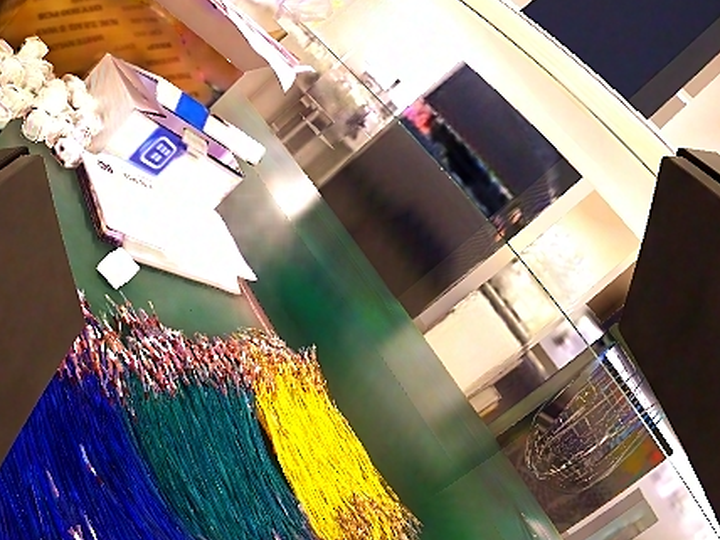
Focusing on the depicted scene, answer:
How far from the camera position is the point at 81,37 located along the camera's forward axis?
0.518m

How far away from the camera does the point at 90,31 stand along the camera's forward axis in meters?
0.517

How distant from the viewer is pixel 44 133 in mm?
443

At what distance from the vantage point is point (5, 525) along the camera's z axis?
7.14 inches

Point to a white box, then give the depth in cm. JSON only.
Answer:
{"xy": [190, 164], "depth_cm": 57.7}

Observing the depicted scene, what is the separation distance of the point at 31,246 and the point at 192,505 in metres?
0.291

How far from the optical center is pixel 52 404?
9.99 inches

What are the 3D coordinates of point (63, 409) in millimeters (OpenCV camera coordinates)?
(-156, 73, 257)

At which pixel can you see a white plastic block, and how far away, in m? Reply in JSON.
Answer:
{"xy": [110, 268], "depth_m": 0.400}

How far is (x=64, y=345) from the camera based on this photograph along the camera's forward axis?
0.067 meters

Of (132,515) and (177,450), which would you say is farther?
(177,450)

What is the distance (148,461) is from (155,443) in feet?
0.054

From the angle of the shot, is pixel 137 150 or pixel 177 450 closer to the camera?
pixel 177 450

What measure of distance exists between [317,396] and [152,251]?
20.8 centimetres

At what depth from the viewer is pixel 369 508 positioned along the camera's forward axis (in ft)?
1.504

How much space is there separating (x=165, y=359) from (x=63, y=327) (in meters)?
0.319

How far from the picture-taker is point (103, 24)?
0.519 meters

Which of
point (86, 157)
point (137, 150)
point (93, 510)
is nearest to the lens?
point (93, 510)

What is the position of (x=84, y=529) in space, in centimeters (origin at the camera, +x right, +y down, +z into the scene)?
(-13.1, 12.4, 22.2)
